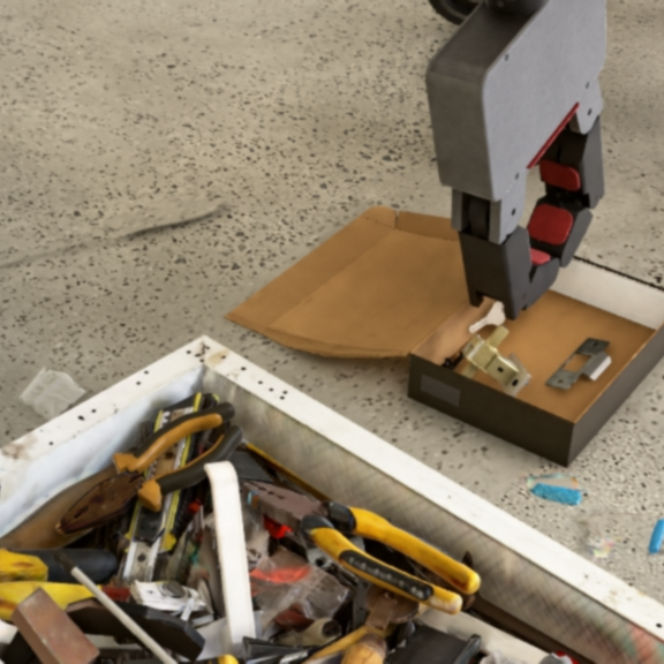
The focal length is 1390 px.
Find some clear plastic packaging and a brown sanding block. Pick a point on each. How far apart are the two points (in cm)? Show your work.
Clear plastic packaging: at (309, 582), depth ≈ 85.7 cm
Brown sanding block: at (52, 624), depth ≈ 77.8 cm
Offset across the image ≈ 14.3 cm
Depth offset = 85.7 - 77.8 = 7.9 cm
Total distance = √(offset across the image² + depth offset²) = √(14.3² + 7.9²) = 16.3 cm
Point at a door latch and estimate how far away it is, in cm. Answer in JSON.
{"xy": [511, 372], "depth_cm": 106.2}
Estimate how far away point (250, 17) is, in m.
1.66
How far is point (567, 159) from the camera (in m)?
1.10
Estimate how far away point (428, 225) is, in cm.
127.2
